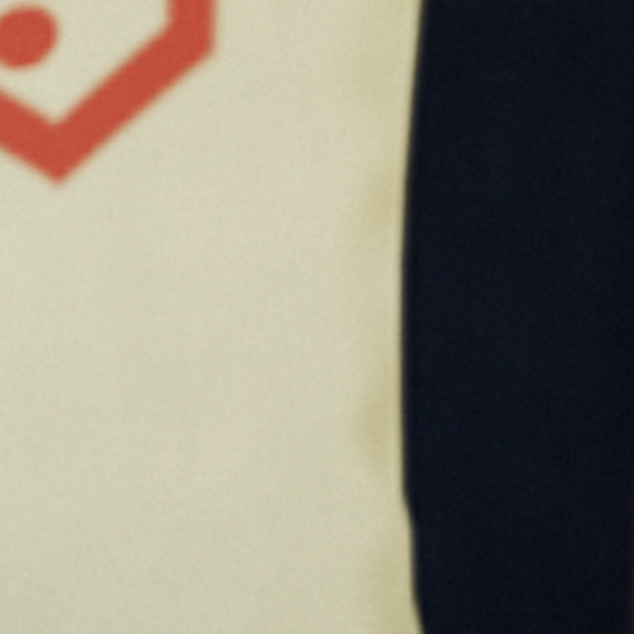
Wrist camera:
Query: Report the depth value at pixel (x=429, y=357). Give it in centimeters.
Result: Looks like 5.6 centimeters.
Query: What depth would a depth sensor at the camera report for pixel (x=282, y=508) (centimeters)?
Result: I'd say 5.8 centimeters.
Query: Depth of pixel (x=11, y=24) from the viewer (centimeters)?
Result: 6.0 centimeters.
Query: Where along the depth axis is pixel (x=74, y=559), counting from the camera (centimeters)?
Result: Pixel (x=74, y=559) sits about 6.0 centimeters away.
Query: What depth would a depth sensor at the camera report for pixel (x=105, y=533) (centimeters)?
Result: Roughly 6.0 centimeters from the viewpoint.
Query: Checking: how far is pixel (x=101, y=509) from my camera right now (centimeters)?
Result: I'd estimate 6.0 centimeters.
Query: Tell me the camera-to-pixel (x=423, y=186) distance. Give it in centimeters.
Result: The depth is 5.6 centimeters.
